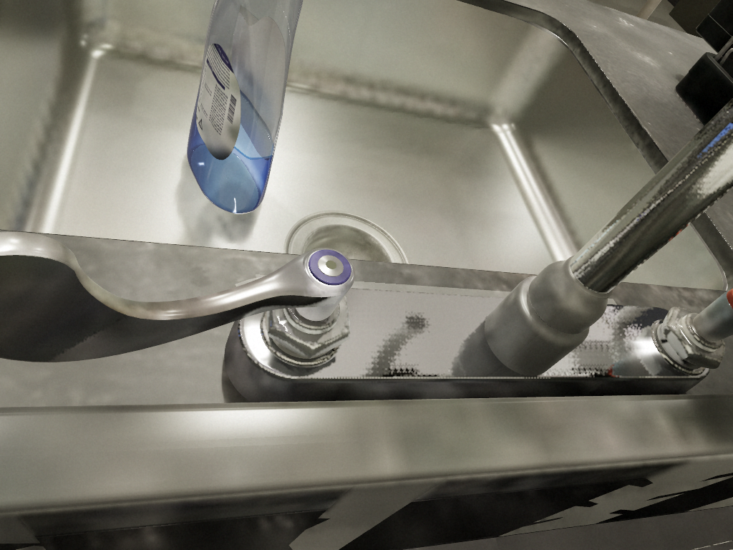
Operator: Depth of the sink faucet located at [645, 225] from the viewer in cm?
Robot: 16.5
Operator: Work out how much farther point [315, 142] lies from the camera than the faucet handle located at [59, 316] does. In cm, please.
Robot: 43.3
Operator: How far into the scene is the bottle located at [255, 71], counting from the camera in cm?
Robot: 34.5
Operator: Figure out whether point [47, 284] or point [330, 365] is nearer the camera.
Robot: point [47, 284]
Operator: Based on this photo, what's the distance between the bottle located at [255, 71] and the faucet handle located at [59, 316] in cm?
Robot: 27.8
Operator: Estimate the distance between the camera and point [380, 145]. In cm, please.
Robot: 57.8
Operator: Need the closer of point [7, 177] and point [71, 23] to the camera.
Robot: point [7, 177]
Operator: Tell me the distance from the camera to point [515, 20]. In cm, please.
Robot: 59.4
